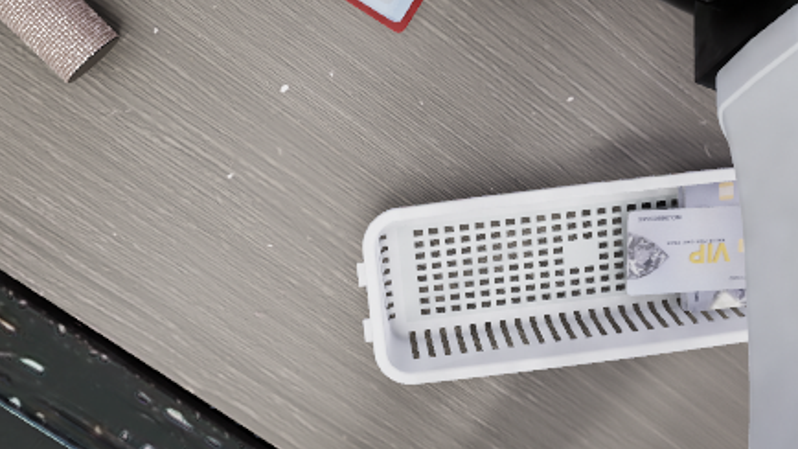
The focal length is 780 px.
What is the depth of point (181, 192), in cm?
46.7
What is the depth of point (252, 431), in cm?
49.8
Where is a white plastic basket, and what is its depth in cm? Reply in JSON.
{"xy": [407, 306], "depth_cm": 48.8}
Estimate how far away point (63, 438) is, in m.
0.491
